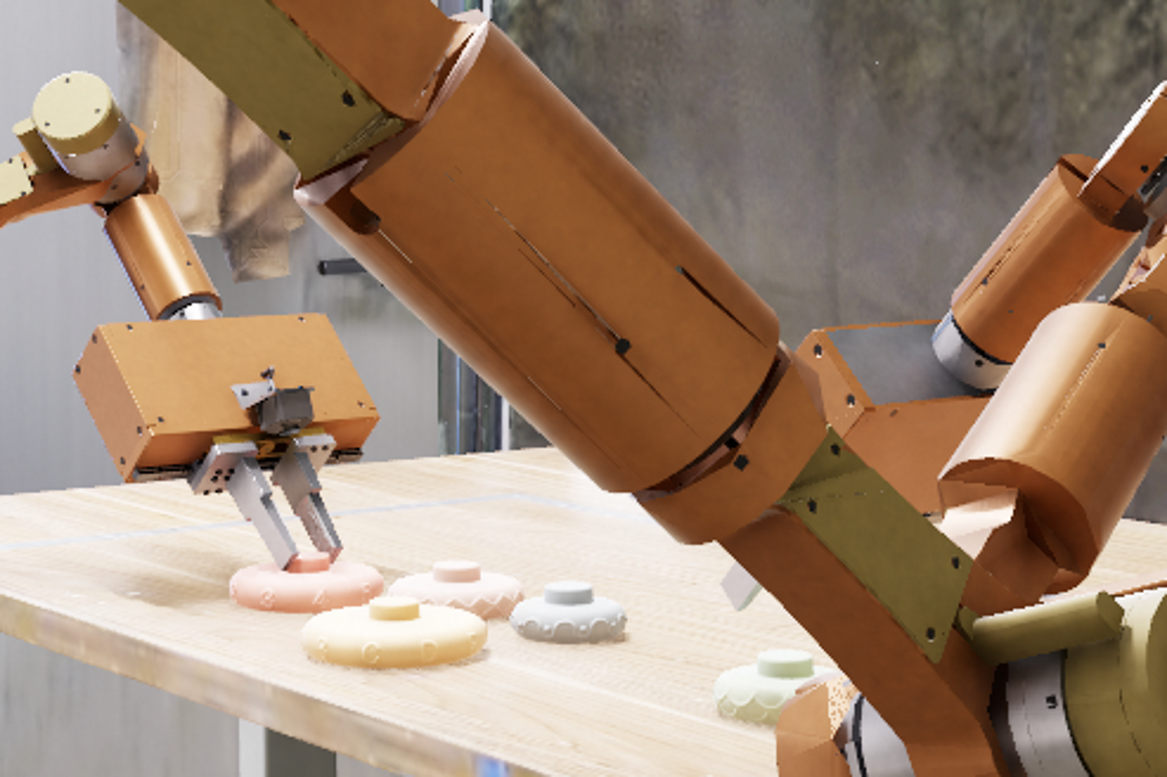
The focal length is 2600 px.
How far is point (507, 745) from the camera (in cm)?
113.6
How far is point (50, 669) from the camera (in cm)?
321.1
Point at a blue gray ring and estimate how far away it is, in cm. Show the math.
Position in the image: (588, 621)
Opposite edges: (513, 612), (624, 612)
Apparent span = 624 - 513 = 111 px
Real span ≈ 5.9 cm
Depth = focal length * real span / apparent span = 2600 * 5.9 / 111 = 138.2 cm
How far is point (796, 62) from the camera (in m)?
2.005
